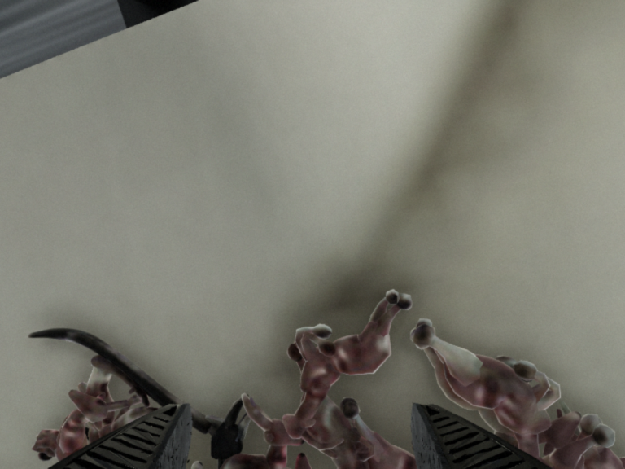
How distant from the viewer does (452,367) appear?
0.561ft

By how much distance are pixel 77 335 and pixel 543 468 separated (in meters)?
0.147

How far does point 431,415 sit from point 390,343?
3.9cm

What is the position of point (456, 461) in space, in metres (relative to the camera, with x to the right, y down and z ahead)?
(0.030, 0.047, 0.129)

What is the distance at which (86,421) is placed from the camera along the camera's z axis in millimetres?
201

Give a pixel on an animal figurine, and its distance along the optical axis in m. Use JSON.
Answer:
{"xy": [312, 383], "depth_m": 0.186}

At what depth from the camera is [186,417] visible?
153 mm

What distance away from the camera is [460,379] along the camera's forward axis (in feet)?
0.562

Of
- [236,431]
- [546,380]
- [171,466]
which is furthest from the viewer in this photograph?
[236,431]

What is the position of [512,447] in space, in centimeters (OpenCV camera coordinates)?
(4.3, 4.6, 13.4)

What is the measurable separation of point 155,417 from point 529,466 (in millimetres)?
84

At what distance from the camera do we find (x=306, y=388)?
0.616 ft

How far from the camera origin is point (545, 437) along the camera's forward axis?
0.575 ft

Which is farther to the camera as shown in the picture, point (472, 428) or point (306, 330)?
point (306, 330)

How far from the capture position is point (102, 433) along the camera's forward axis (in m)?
0.201

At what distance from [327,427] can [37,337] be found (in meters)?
0.101

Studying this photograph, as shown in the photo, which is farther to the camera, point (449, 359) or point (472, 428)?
point (449, 359)

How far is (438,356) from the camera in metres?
0.178
